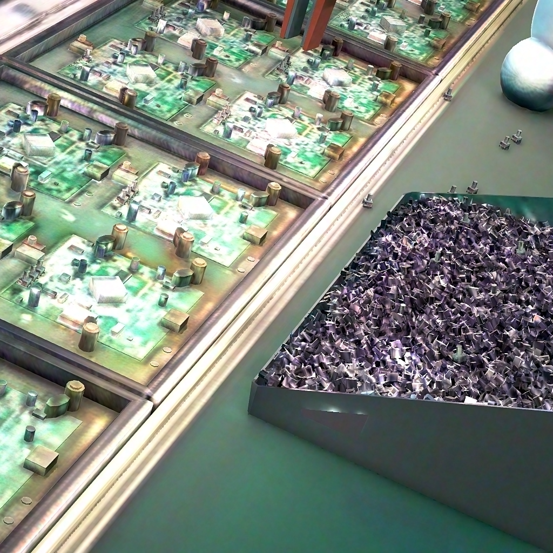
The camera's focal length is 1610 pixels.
Q1. the depth at the silver conveyor rails located at (153, 424)?
A1. Along the camera's viewing axis, the silver conveyor rails located at (153, 424) is 87.6 cm out.

Q2. The green circuit board located at (222, 32) is how far from the camera?
A2. The green circuit board located at (222, 32) is at a depth of 139.0 cm.

Q3. I'm wondering how far the silver conveyor rails located at (153, 424) is from the green circuit board located at (222, 32).
A3. The direct distance between the green circuit board located at (222, 32) and the silver conveyor rails located at (153, 424) works out to 59.1 cm.

